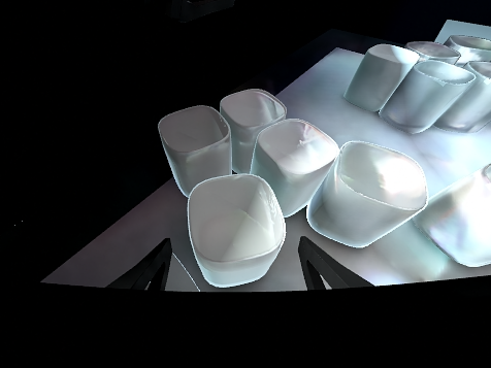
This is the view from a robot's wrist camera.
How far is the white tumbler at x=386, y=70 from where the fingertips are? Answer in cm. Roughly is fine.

About 38 centimetres.

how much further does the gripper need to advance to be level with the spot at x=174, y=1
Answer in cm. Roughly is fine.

About 13 centimetres.

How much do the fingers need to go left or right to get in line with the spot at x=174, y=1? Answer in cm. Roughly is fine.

5 centimetres left.

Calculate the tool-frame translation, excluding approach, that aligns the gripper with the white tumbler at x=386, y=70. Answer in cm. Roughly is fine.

26 centimetres right; 11 centimetres up.

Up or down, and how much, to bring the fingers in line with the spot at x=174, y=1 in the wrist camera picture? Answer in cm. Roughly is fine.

16 centimetres up.

